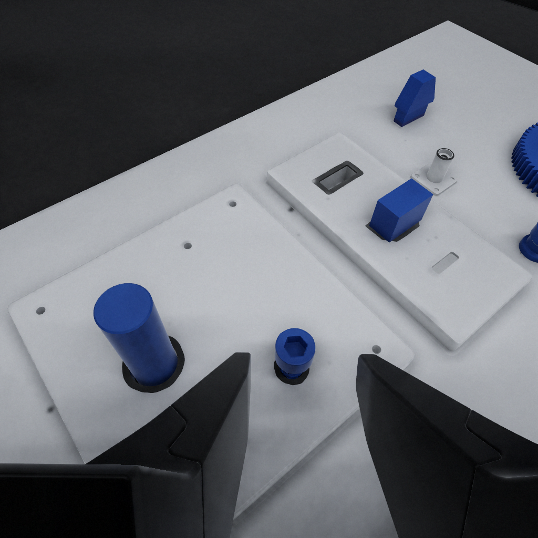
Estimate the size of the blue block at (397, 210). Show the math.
Physical size ≈ 2.7 cm
Edge pixels: (373, 228), (427, 190)
Size in pixels = √((427 - 373)² + (228 - 190)²) = 66 px
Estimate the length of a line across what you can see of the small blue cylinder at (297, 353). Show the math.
Physical size ≈ 1.3 cm
Edge pixels: (274, 353), (314, 353)
Size in pixels = 314 - 274 = 40 px
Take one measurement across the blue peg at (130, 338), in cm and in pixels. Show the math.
Physical size ≈ 1.6 cm
Edge pixels: (115, 350), (160, 318)
Size in pixels = √((160 - 115)² + (350 - 318)²) = 55 px
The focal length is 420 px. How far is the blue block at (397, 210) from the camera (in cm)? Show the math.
Distance from the camera = focal length × physical size / size in pixels = 420 × 2.7 / 66 = 17.2 cm
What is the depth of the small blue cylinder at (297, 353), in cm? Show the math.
Distance from the camera = focal length × physical size / size in pixels = 420 × 1.3 / 40 = 13.7 cm
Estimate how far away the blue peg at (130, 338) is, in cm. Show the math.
Distance from the camera = focal length × physical size / size in pixels = 420 × 1.6 / 55 = 12.2 cm
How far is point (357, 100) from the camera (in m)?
0.254
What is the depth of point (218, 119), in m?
0.255
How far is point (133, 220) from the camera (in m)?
0.198
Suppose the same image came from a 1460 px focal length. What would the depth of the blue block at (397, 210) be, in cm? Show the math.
Distance from the camera = focal length × physical size / size in pixels = 1460 × 2.7 / 66 = 59.7 cm
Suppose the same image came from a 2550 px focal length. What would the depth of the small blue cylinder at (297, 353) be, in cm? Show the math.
Distance from the camera = focal length × physical size / size in pixels = 2550 × 1.3 / 40 = 82.9 cm
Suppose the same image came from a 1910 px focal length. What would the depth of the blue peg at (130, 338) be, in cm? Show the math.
Distance from the camera = focal length × physical size / size in pixels = 1910 × 1.6 / 55 = 55.6 cm
